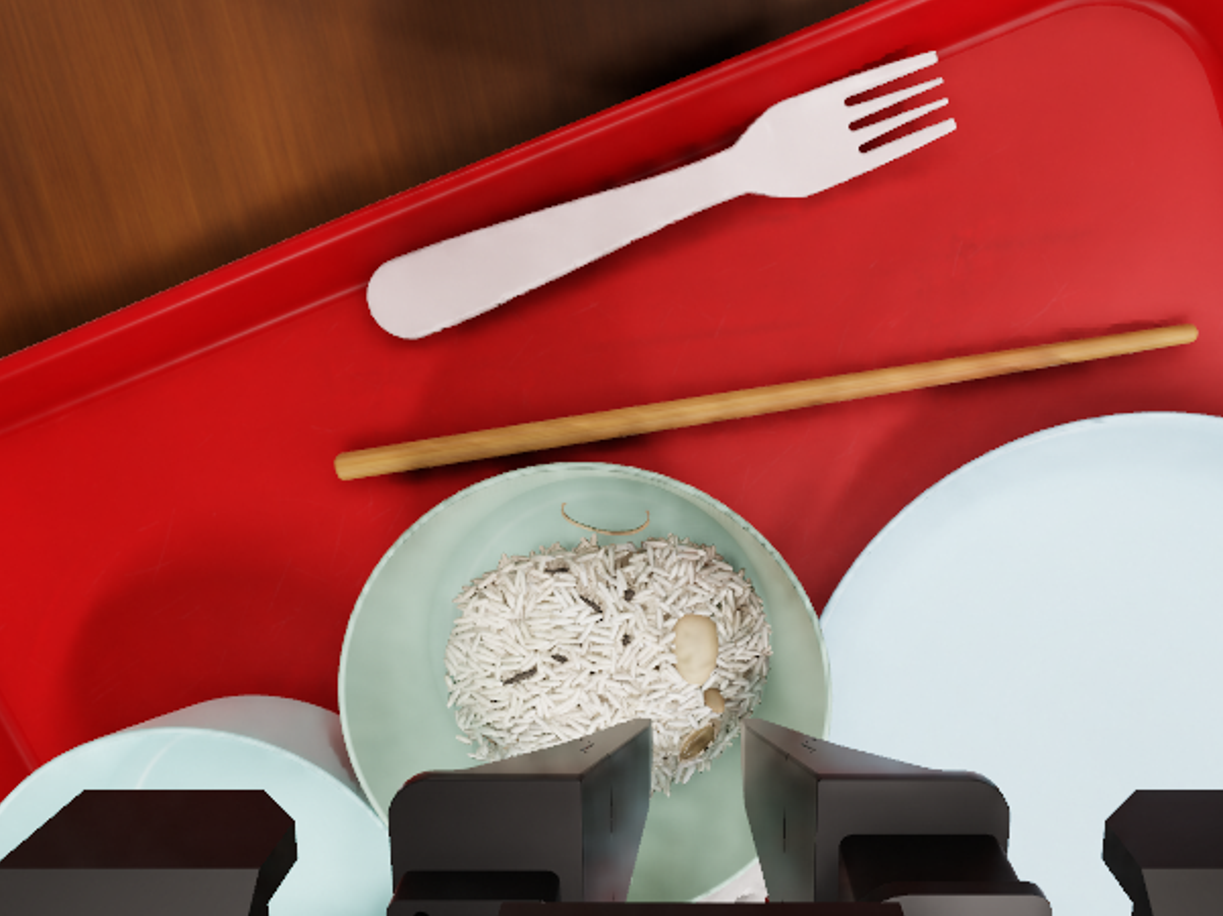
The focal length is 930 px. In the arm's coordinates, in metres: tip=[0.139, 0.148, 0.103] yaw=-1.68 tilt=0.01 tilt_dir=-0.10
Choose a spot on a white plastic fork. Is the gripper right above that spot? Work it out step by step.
White plastic fork: pixel (532, 255)
Going straight down, the gripper lands at: (695, 651)
Gap right in the picture ~ -0.044 m
Gap up in the picture ~ 0.107 m
Picture right, in the arm's axes = (cos(yaw), sin(yaw)) = (cos(-1.68), sin(-1.68)) = (-0.109, -0.994)
Picture up, in the arm's axes = (-sin(yaw), cos(yaw)) = (0.994, -0.109)
Move = gap right * picture right + gap up * picture up = -0.044 * (-0.109, -0.994) + 0.107 * (0.994, -0.109) = (0.111, 0.032) m
New position = tip + move = (0.139, 0.148) + (0.111, 0.032) = (0.250, 0.180) m
Distance to move = sqrt(0.111**2 + 0.032**2) = 0.116 m
Lined up (within 0.02 m)? 0.116 >= 0.02, so no
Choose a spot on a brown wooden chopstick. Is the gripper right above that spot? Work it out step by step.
Brown wooden chopstick: pixel (513, 442)
Going straight down, the gripper lands at: (695, 651)
Gap right in the picture ~ -0.050 m
Gap up in the picture ~ 0.057 m
Picture right, in the arm's axes = (cos(yaw), sin(yaw)) = (cos(-1.68), sin(-1.68)) = (-0.109, -0.994)
Picture up, in the arm's axes = (-sin(yaw), cos(yaw)) = (0.994, -0.109)
Move = gap right * picture right + gap up * picture up = -0.050 * (-0.109, -0.994) + 0.057 * (0.994, -0.109) = (0.062, 0.043) m
New position = tip + move = (0.139, 0.148) + (0.062, 0.043) = (0.201, 0.191) m
Distance to move = sqrt(0.062**2 + 0.043**2) = 0.075 m
Lined up (within 0.02 m)? 0.075 >= 0.02, so no
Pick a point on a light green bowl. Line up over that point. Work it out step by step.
Light green bowl: pixel (389, 662)
Going straight down, the gripper lands at: (695, 651)
Gap right in the picture ~ -0.081 m
Gap up in the picture ~ 0.002 m
Picture right, in the arm's axes = (cos(yaw), sin(yaw)) = (cos(-1.68), sin(-1.68)) = (-0.109, -0.994)
Picture up, in the arm's axes = (-sin(yaw), cos(yaw)) = (0.994, -0.109)
Move = gap right * picture right + gap up * picture up = -0.081 * (-0.109, -0.994) + 0.002 * (0.994, -0.109) = (0.011, 0.080) m
New position = tip + move = (0.139, 0.148) + (0.011, 0.080) = (0.150, 0.228) m
Distance to move = sqrt(0.011**2 + 0.080**2) = 0.081 m
Lined up to begin with (within 0.02 m)? 0.081 >= 0.02, so no
